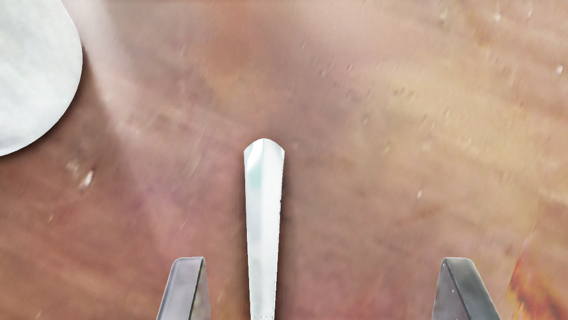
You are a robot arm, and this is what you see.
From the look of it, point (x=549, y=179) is 20 cm from the camera.
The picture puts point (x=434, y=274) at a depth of 19 cm.
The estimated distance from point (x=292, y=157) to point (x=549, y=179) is 9 cm.
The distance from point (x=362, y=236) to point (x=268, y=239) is 3 cm.
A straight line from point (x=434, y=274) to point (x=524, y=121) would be 6 cm long.
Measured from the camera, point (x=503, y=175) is 20 cm away.
